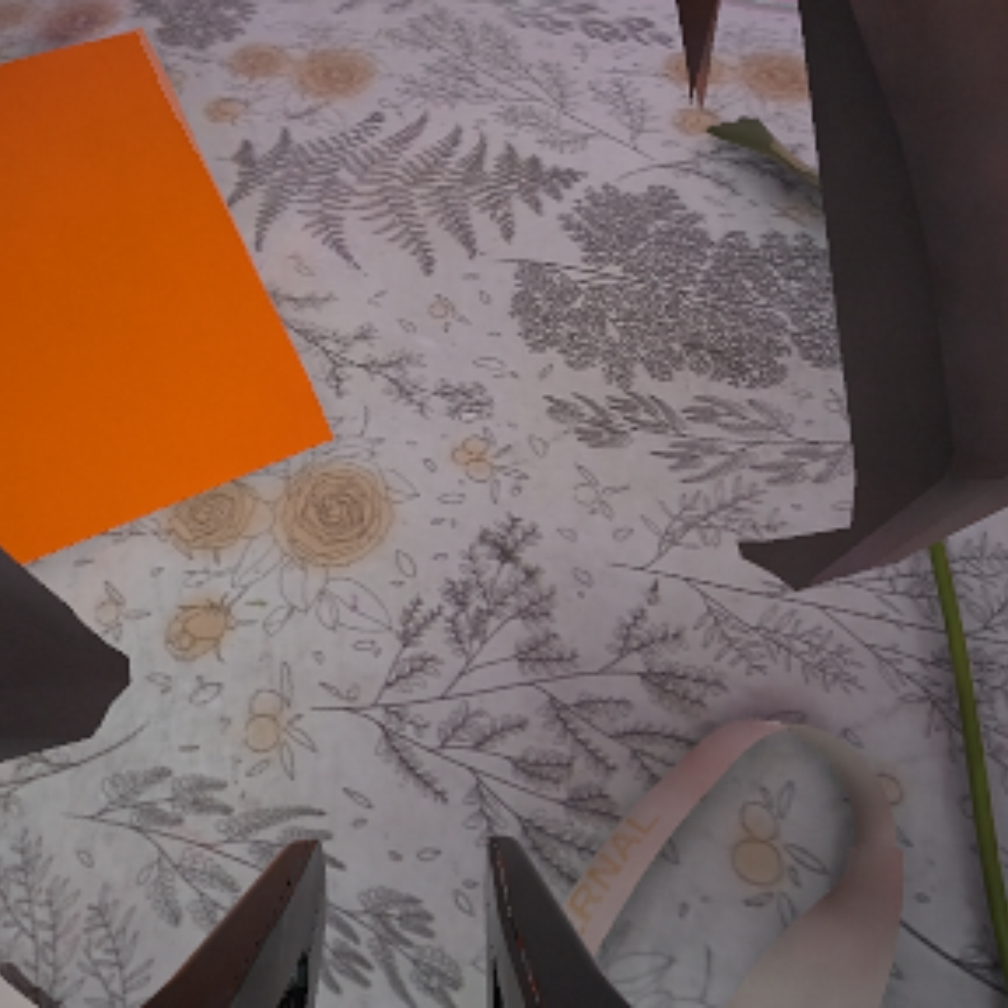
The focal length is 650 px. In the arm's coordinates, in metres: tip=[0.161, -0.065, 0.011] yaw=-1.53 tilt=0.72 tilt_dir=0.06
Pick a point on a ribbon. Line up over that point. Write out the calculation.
Ribbon: at (810, 960)
Going straight down, the gripper lands at: (427, 849)
Error right in the picture ≈ 0.093 m
Error up in the picture ≈ -0.023 m
Picture right, in the arm's axes = (cos(yaw), sin(yaw)) = (cos(-1.53), sin(-1.53)) = (0.041, -0.999)
Picture up, in the arm's axes = (-sin(yaw), cos(yaw)) = (0.999, 0.041)
Move = error right * picture right + error up * picture up = 0.093 * (0.041, -0.999) + (-0.023) * (0.999, 0.041) = (-0.019, -0.094) m
New position = tip + move = (0.161, -0.065) + (-0.019, -0.094) = (0.142, -0.159) m
Distance to move = sqrt((-0.019)^2 + (-0.094)^2) = 0.096 m
Lined up already (within 0.02 m)? 0.096 >= 0.02, so no
